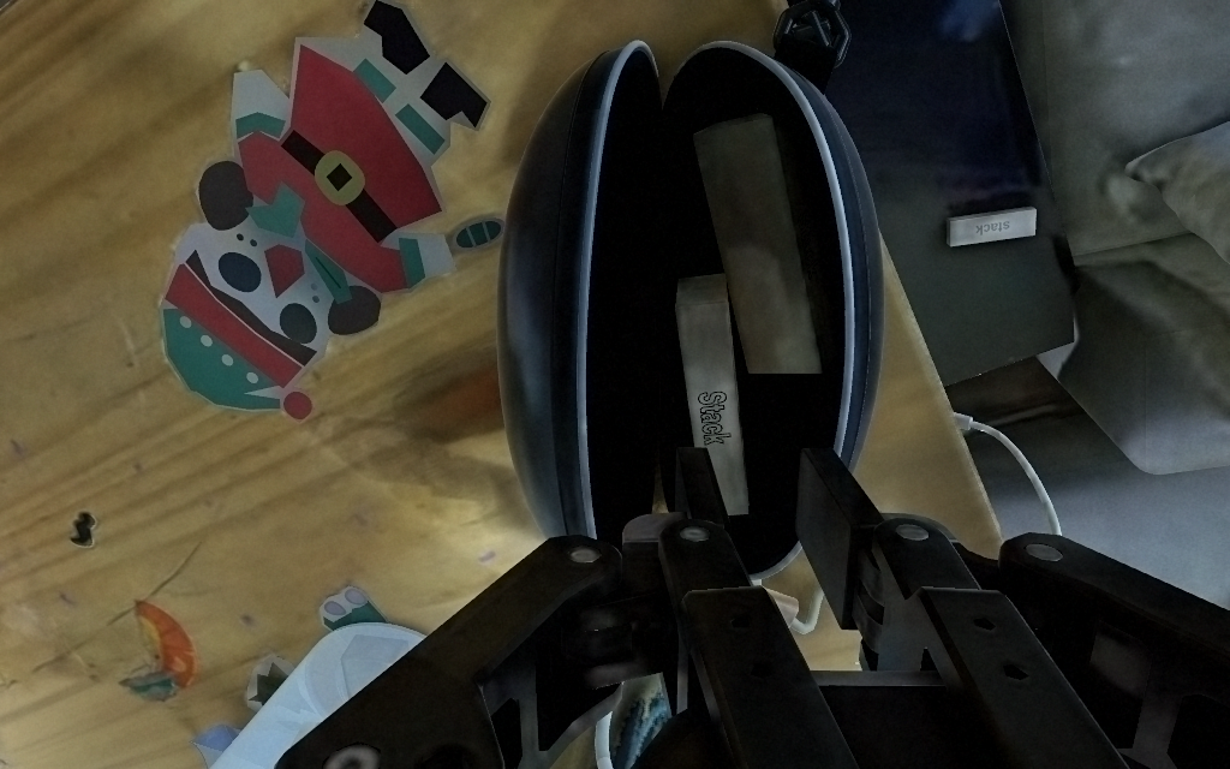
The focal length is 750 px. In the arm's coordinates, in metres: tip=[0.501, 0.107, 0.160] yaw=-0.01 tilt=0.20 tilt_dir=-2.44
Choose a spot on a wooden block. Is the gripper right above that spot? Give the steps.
Wooden block: pixel (714, 388)
Going straight down, the gripper lands at: (748, 360)
Error right in the image ≈ -0.010 m
Error up in the image ≈ -0.004 m
Image right, in the arm's axes = (cos(yaw), sin(yaw)) = (cos(-0.01), sin(-0.01)) = (1.000, -0.010)
Image up, in the arm's axes = (-sin(yaw), cos(yaw)) = (0.010, 1.000)
Move = error right × image right + error up × image up = -0.010 × (1.000, -0.010) + (-0.004) × (0.010, 1.000) = (-0.010, -0.004) m
New position = tip + move = (0.501, 0.107) + (-0.010, -0.004) = (0.491, 0.103) m
Distance to move = √((-0.010)² + (-0.004)²) = 0.011 m
Lined up (within 0.02 m)? 0.011 < 0.02, so yes
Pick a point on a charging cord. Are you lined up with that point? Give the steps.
Charging cord: pixel (963, 422)
Going straight down, the gripper lands at: (748, 360)
Error right in the image ≈ 0.122 m
Error up in the image ≈ -0.095 m
Image right, in the arm's axes = (cos(yaw), sin(yaw)) = (cos(-0.01), sin(-0.01)) = (1.000, -0.010)
Image up, in the arm's axes = (-sin(yaw), cos(yaw)) = (0.010, 1.000)
Move = error right × image right + error up × image up = 0.122 × (1.000, -0.010) + (-0.095) × (0.010, 1.000) = (0.121, -0.096) m
New position = tip + move = (0.501, 0.107) + (0.121, -0.096) = (0.622, 0.011) m
Distance to move = √(0.121² + (-0.096)²) = 0.154 m
Lined up (within 0.02 m)? 0.154 ≥ 0.02, so no
